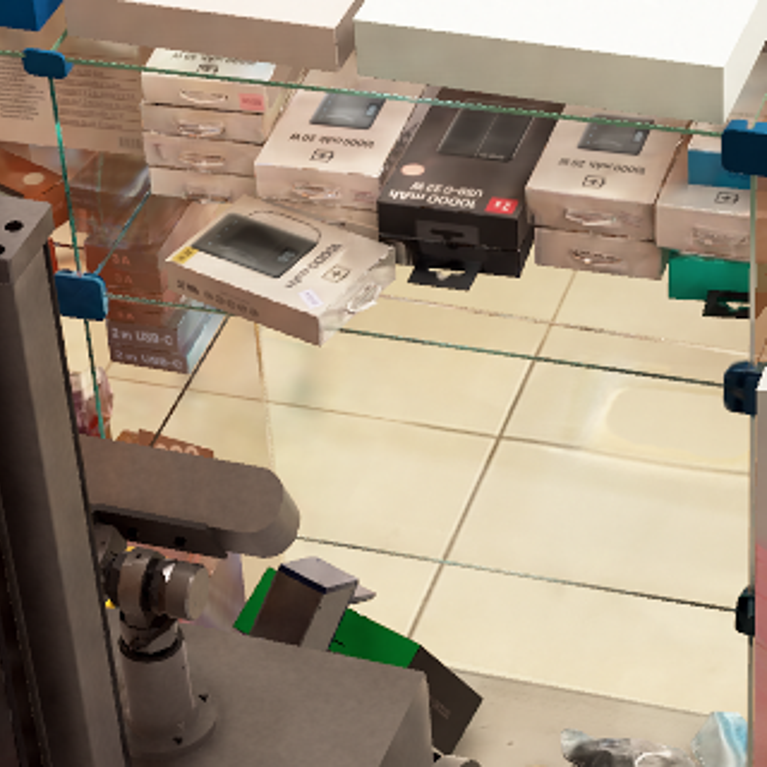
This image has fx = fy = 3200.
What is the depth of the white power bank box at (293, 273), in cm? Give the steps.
Actual size ~ 14.5 cm
Edges: (191, 238), (376, 303)
Size in pixels = sqrt((376 - 191)**2 + (303 - 238)**2) = 196 px
Depth = focal length * actual size / size in pixels = 3200 * 14.5 / 196 = 236.7 cm
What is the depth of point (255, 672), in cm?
198.0
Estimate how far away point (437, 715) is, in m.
2.745
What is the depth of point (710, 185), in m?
2.235
